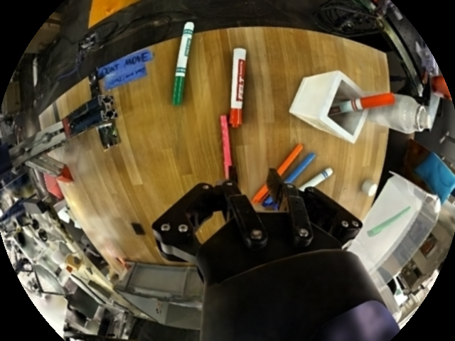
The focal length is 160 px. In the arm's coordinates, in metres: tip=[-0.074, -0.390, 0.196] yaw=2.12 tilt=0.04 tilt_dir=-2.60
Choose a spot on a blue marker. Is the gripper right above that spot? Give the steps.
Blue marker: at (301, 167)
Spot straight below the gripper: (241, 148)
Error right in the image ≈ 0.111 m
Error up in the image ≈ -0.022 m
Image right, in the arm's axes = (cos(yaw), sin(yaw)) = (cos(2.12), sin(2.12)) = (-0.522, 0.853)
Image up, in the arm's axes = (-sin(yaw), cos(yaw)) = (-0.853, -0.522)
Move = error right × image right + error up × image up = 0.111 × (-0.522, 0.853) + (-0.022) × (-0.853, -0.522) = (-0.039, 0.106) m
New position = tip + move = (-0.074, -0.390) + (-0.039, 0.106) = (-0.113, -0.284) m
Distance to move = √((-0.039)² + 0.106²) = 0.113 m
Lined up (within 0.02 m)? 0.113 ≥ 0.02, so no
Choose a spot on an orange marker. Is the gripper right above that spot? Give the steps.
Orange marker: at (294, 152)
Spot straight below the gripper: (241, 148)
Error right in the image ≈ 0.090 m
Error up in the image ≈ 0.003 m
Image right, in the arm's axes = (cos(yaw), sin(yaw)) = (cos(2.12), sin(2.12)) = (-0.522, 0.853)
Image up, in the arm's axes = (-sin(yaw), cos(yaw)) = (-0.853, -0.522)
Move = error right × image right + error up × image up = 0.090 × (-0.522, 0.853) + 0.003 × (-0.853, -0.522) = (-0.050, 0.075) m
New position = tip + move = (-0.074, -0.390) + (-0.050, 0.075) = (-0.124, -0.315) m
Distance to move = √((-0.050)² + 0.075²) = 0.090 m
Lined up (within 0.02 m)? 0.090 ≥ 0.02, so no
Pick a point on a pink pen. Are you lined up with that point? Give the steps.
Pink pen: at (224, 133)
Spot straight below the gripper: (241, 148)
Error right in the image ≈ -0.030 m
Error up in the image ≈ 0.025 m
Image right, in the arm's axes = (cos(yaw), sin(yaw)) = (cos(2.12), sin(2.12)) = (-0.522, 0.853)
Image up, in the arm's axes = (-sin(yaw), cos(yaw)) = (-0.853, -0.522)
Move = error right × image right + error up × image up = -0.030 × (-0.522, 0.853) + 0.025 × (-0.853, -0.522) = (-0.006, -0.039) m
New position = tip + move = (-0.074, -0.390) + (-0.006, -0.039) = (-0.080, -0.429) m
Distance to move = √((-0.006)² + (-0.039)²) = 0.039 m
Lined up (within 0.02 m)? 0.039 ≥ 0.02, so no
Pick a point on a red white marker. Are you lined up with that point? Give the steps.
Red white marker: at (237, 88)
Spot straight below the gripper: (241, 148)
Error right in the image ≈ -0.016 m
Error up in the image ≈ 0.094 m
Image right, in the arm's axes = (cos(yaw), sin(yaw)) = (cos(2.12), sin(2.12)) = (-0.522, 0.853)
Image up, in the arm's axes = (-sin(yaw), cos(yaw)) = (-0.853, -0.522)
Move = error right × image right + error up × image up = -0.016 × (-0.522, 0.853) + 0.094 × (-0.853, -0.522) = (-0.072, -0.063) m
New position = tip + move = (-0.074, -0.390) + (-0.072, -0.063) = (-0.146, -0.453) m
Distance to move = √((-0.072)² + (-0.063)²) = 0.096 m
Lined up (within 0.02 m)? 0.096 ≥ 0.02, so no
